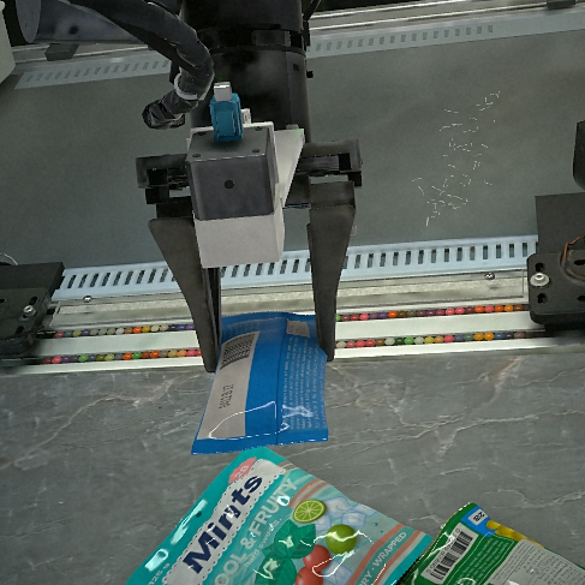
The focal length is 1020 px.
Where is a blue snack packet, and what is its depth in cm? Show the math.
Location: (276, 356)
Opposite edges: (212, 383), (324, 380)
Apparent size = √((324 - 212)² + (383 - 380)²) = 112 px
True size ≈ 5.0 cm
Depth = focal length × true size / apparent size = 1020 × 5.0 / 112 = 45.5 cm
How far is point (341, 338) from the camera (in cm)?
81.4
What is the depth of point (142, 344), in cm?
84.6
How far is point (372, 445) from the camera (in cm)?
72.3
